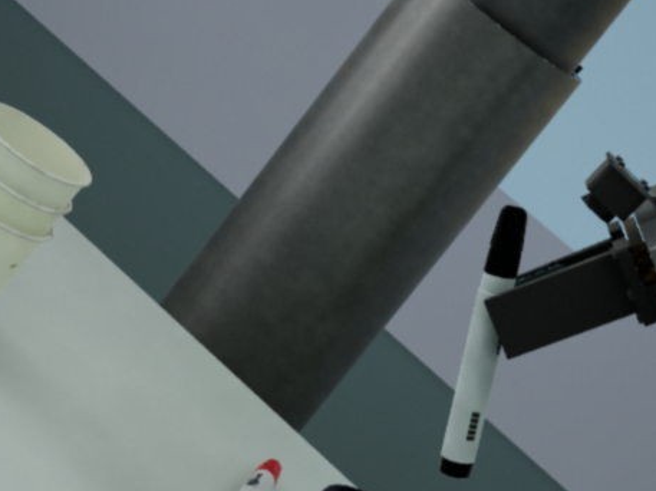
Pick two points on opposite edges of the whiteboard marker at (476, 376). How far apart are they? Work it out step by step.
Actual span ≈ 10.0 cm
Endpoints: (453, 477), (499, 277)
Span in the image = √((499 − 453)² + (477 − 277)²) = 205 px
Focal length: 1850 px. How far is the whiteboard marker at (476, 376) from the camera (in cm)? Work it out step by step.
Depth = focal length × actual span ÷ span in the image = 1850 × 10.0 ÷ 205 = 90.2 cm
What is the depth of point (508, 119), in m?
1.395
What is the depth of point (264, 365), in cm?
144.2
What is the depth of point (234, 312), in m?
1.439
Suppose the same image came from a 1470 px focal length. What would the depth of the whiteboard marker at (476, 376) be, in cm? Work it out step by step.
Depth = focal length × actual span ÷ span in the image = 1470 × 10.0 ÷ 205 = 71.7 cm
